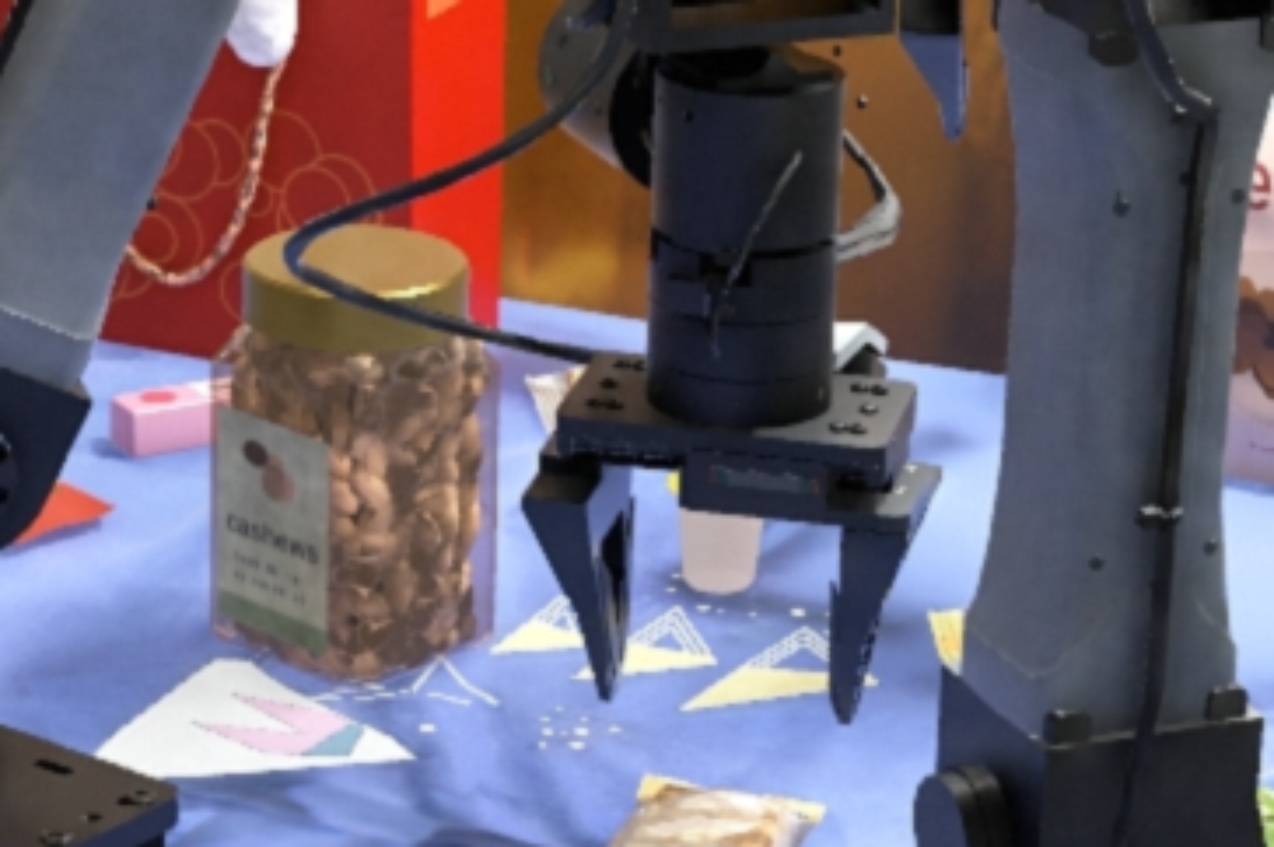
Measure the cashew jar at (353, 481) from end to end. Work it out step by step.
Real size: about 11.7 cm
Opposite edges: (349, 688), (356, 353)
Size in pixels = sqrt((356 - 349)^2 + (688 - 353)^2) = 335 px
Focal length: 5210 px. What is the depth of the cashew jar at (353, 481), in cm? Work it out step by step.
Depth = focal length * real size / size in pixels = 5210 * 11.7 / 335 = 182.0 cm
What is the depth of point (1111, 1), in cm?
128.7
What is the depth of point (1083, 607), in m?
1.358
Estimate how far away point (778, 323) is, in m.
1.559
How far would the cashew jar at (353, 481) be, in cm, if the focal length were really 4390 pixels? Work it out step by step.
Depth = focal length * real size / size in pixels = 4390 * 11.7 / 335 = 153.3 cm
